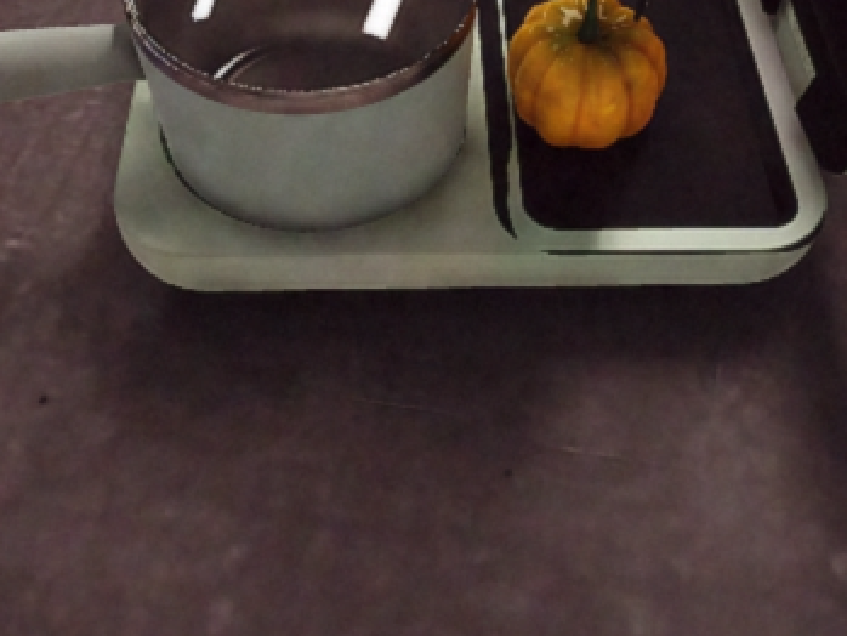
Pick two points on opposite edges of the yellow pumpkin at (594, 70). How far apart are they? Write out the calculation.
True size ≈ 8.2 cm
Edges: (507, 70), (666, 70)
Size in the image = 666 − 507 = 159 px
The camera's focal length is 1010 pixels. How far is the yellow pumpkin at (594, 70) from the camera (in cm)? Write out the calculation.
Distance from the camera = focal length × true size / size in the image = 1010 × 8.2 / 159 = 52.1 cm
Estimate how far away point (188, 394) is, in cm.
48.8
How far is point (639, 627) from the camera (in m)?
0.44
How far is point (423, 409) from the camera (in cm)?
49.3
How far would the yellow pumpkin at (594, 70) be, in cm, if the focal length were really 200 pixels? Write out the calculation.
Distance from the camera = focal length × true size / size in the image = 200 × 8.2 / 159 = 10.3 cm
